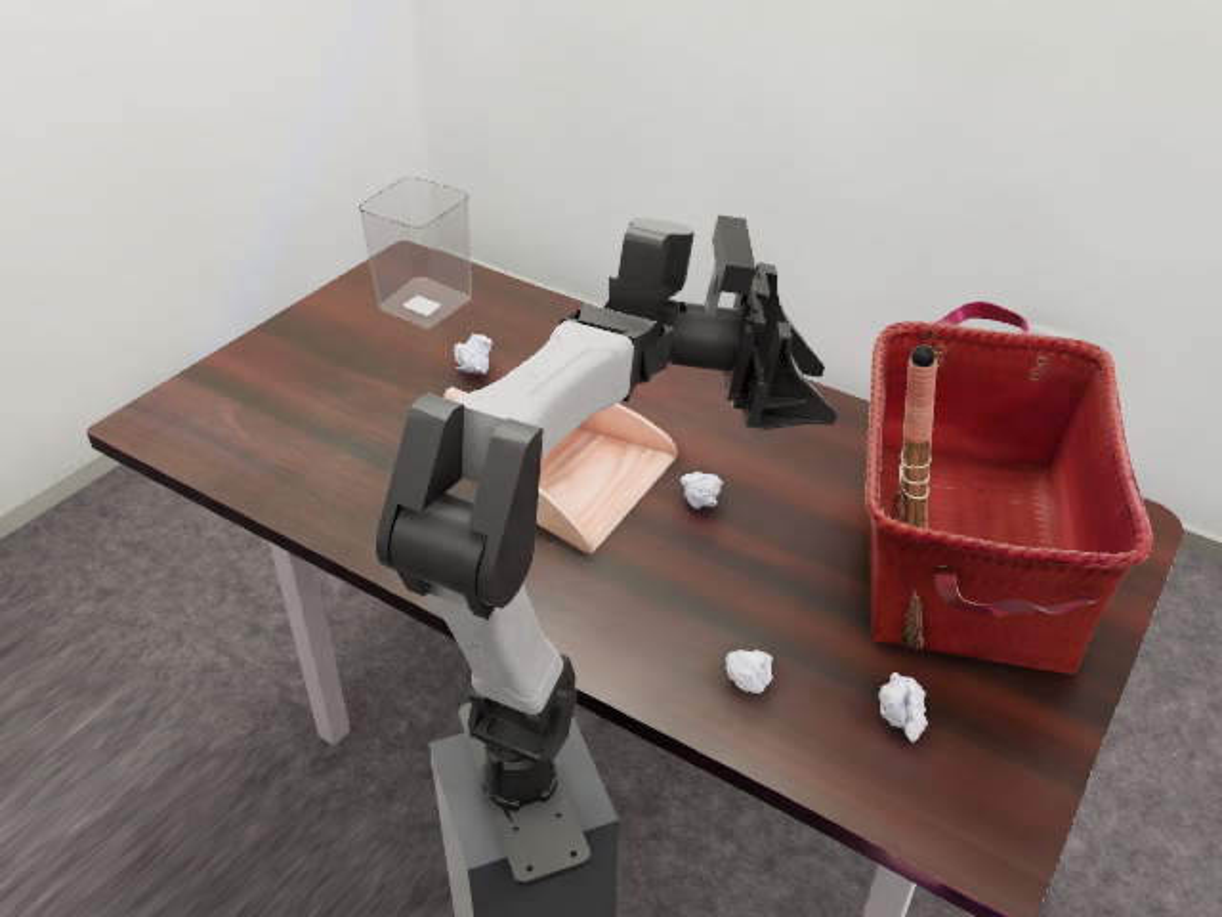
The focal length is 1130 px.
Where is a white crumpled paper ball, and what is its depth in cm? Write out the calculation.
Location: (894, 694)
Endpoints: (883, 686), (925, 720)
Size in pixels = √((925 − 883)² + (720 − 686)²) = 54 px
Physical size ≈ 4.9 cm
Depth = focal length × physical size / size in pixels = 1130 × 4.9 / 54 = 102.5 cm
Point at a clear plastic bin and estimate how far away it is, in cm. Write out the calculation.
Location: (415, 239)
Endpoints: (411, 176), (421, 328)
Size in pixels = √((421 − 411)² + (328 − 176)²) = 152 px
Physical size ≈ 22.1 cm
Depth = focal length × physical size / size in pixels = 1130 × 22.1 / 152 = 164.3 cm
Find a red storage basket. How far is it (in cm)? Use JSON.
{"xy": [1022, 537], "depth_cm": 129.8}
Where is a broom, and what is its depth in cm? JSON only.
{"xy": [917, 484], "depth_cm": 109.3}
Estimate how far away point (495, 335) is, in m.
1.608
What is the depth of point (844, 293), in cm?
246.9
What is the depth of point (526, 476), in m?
0.740
